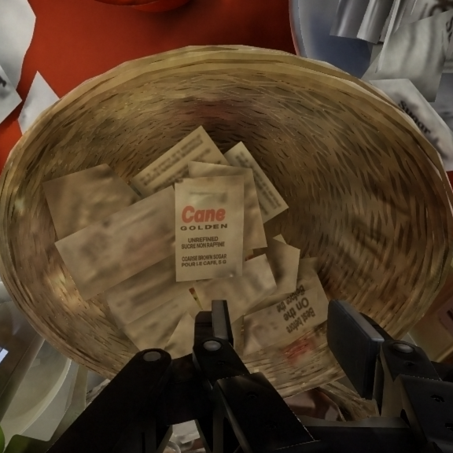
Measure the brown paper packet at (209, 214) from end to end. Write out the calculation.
Actual span ≈ 6.1 cm
Endpoints: (209, 176), (210, 278)
Apparent span = √((210 − 209)² + (278 − 176)²) = 102 px
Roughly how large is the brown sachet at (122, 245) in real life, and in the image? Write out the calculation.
Actual span ≈ 7.1 cm
Endpoints: (69, 272), (175, 219)
Apparent span = √((175 − 69)² + (272 − 219)²) = 119 px
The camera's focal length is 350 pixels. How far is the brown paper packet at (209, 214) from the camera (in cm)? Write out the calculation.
Depth = focal length × actual span ÷ apparent span = 350 × 6.1 ÷ 102 = 20.9 cm
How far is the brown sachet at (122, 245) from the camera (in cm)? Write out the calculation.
Depth = focal length × actual span ÷ apparent span = 350 × 7.1 ÷ 119 = 20.9 cm
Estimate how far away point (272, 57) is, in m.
0.123
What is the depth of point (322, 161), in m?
0.203
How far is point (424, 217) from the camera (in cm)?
16.1
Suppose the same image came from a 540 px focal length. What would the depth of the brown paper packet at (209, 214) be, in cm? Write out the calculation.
Depth = focal length × actual span ÷ apparent span = 540 × 6.1 ÷ 102 = 32.3 cm
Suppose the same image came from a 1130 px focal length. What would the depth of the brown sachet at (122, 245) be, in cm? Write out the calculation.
Depth = focal length × actual span ÷ apparent span = 1130 × 7.1 ÷ 119 = 67.4 cm
